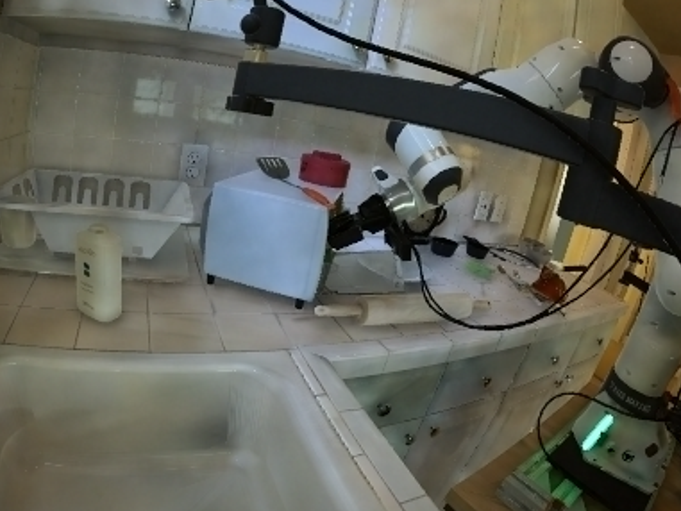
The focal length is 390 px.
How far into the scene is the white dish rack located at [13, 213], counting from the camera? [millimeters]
550mm
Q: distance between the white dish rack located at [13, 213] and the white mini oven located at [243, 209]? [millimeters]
454mm
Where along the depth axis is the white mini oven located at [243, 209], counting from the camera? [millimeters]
683mm
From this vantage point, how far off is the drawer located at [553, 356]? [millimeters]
1028mm
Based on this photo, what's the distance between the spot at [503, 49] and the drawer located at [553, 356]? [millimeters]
884mm
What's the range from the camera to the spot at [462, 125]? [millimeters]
186mm
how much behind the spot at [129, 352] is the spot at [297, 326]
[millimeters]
195mm
